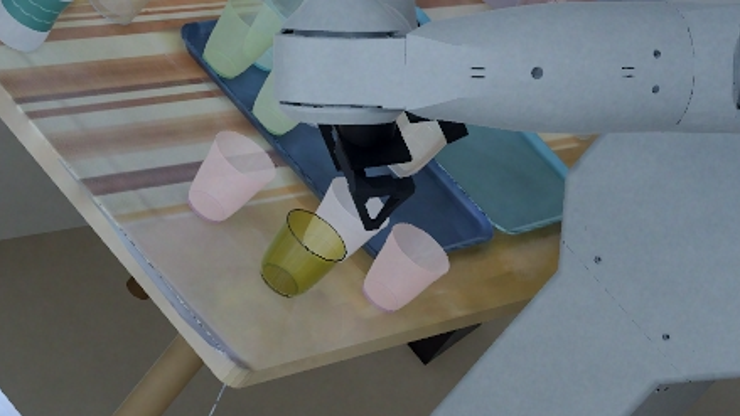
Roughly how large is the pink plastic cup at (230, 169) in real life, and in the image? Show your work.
Real size ≈ 9.4 cm
Opposite edges: (189, 204), (258, 146)
Size in the image = √((258 − 189)² + (204 − 146)²) = 90 px
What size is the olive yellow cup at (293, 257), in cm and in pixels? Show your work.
Real size ≈ 9.2 cm
Opposite edges: (267, 284), (328, 223)
Size in the image = √((328 − 267)² + (284 − 223)²) = 86 px
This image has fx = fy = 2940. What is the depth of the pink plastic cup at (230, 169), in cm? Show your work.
Distance from the camera = focal length × real size / size in the image = 2940 × 9.4 / 90 = 307.1 cm
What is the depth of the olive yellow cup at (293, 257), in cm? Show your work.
Distance from the camera = focal length × real size / size in the image = 2940 × 9.2 / 86 = 314.5 cm
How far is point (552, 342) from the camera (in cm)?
293.8
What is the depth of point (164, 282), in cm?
287.4
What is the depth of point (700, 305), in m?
2.844
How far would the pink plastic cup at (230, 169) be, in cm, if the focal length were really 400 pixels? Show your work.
Distance from the camera = focal length × real size / size in the image = 400 × 9.4 / 90 = 41.8 cm
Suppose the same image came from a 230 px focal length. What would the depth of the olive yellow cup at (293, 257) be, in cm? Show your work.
Distance from the camera = focal length × real size / size in the image = 230 × 9.2 / 86 = 24.6 cm
